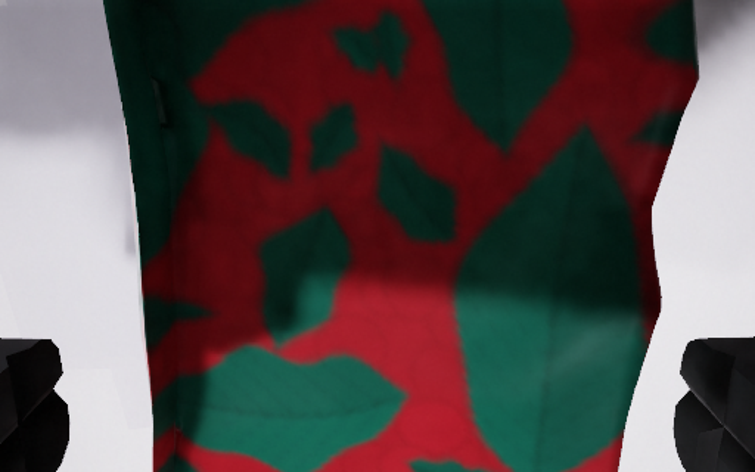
Lining up the fingers on the spot at pixel <189, 217> means moving them 1 inch to the left and 1 inch up.
Relative to the gripper, the spot at pixel <261, 407> is on the left.
The spot at pixel <146, 438> sits 5 inches from the gripper's fingertips.
